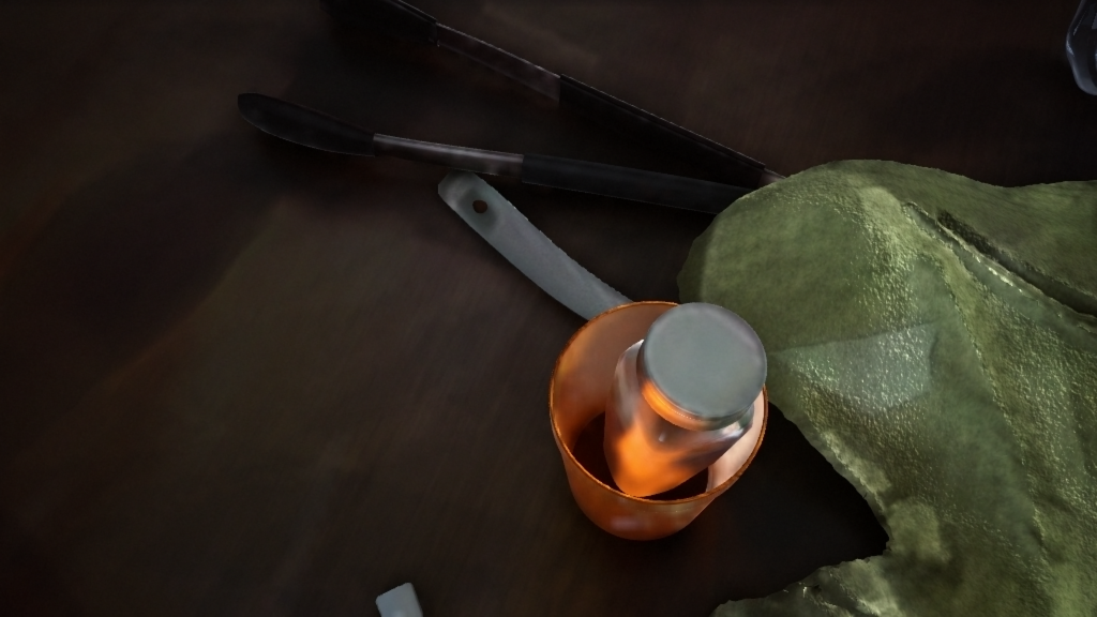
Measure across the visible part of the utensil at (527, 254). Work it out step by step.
Real size: about 2.1 cm
Edge pixels: (516, 268), (544, 234)
Apparent size = sqrt((544 - 516)^2 + (268 - 234)^2) = 44 px
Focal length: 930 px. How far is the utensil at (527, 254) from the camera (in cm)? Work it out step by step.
Distance from the camera = focal length * real size / apparent size = 930 * 2.1 / 44 = 44.4 cm
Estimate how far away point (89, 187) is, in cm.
47.1
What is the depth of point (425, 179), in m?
0.472
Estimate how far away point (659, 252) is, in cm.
45.2
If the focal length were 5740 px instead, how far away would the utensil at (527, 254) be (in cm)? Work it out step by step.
Distance from the camera = focal length * real size / apparent size = 5740 * 2.1 / 44 = 274.0 cm
